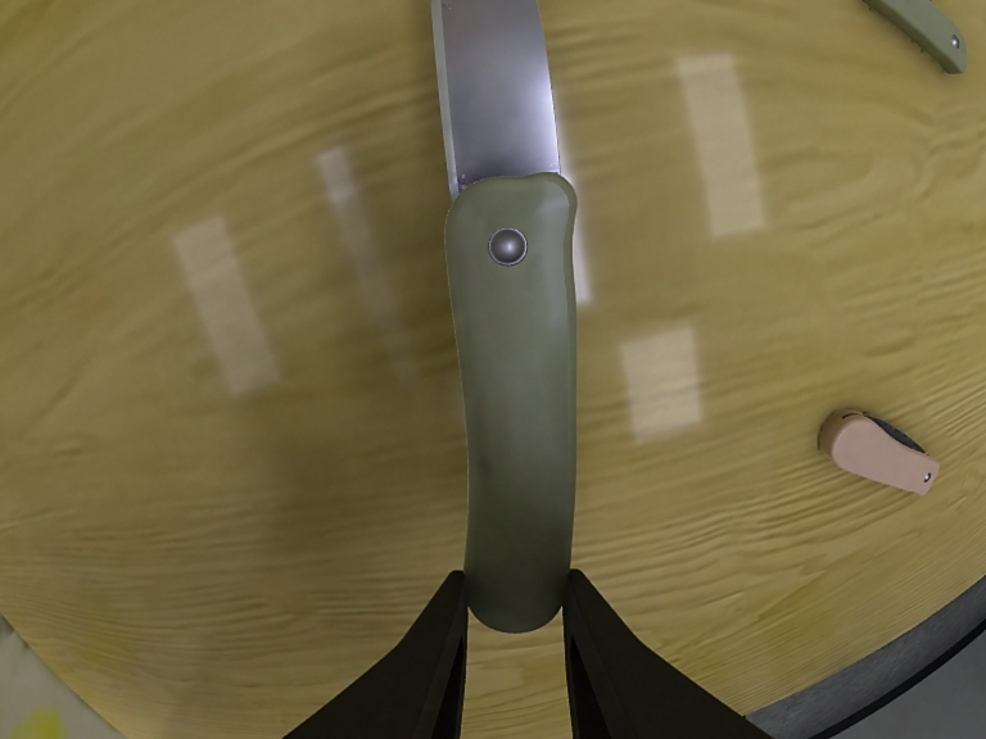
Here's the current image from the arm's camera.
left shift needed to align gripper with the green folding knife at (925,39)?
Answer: Nope
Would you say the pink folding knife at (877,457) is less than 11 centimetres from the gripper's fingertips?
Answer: Nope
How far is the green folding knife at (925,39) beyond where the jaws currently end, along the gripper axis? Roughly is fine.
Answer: 6 centimetres along the approach axis.
